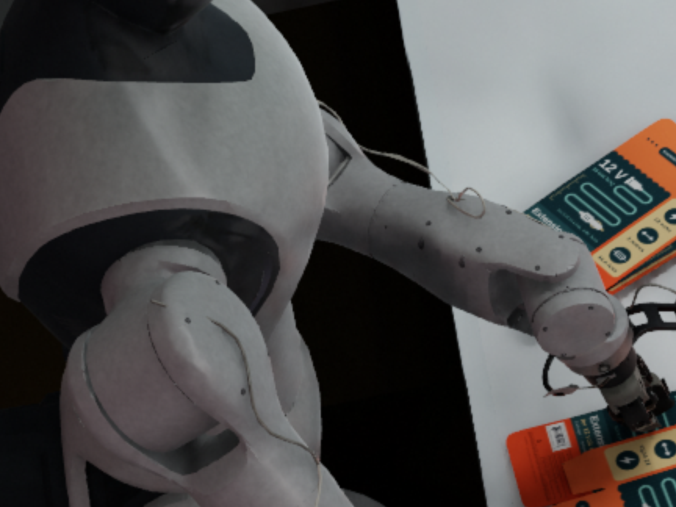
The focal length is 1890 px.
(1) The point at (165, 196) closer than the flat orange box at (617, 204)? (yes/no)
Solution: Yes.
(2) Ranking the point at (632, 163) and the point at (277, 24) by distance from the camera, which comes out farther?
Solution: The point at (277, 24).
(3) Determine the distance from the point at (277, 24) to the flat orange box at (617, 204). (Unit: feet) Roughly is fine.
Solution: 3 feet.
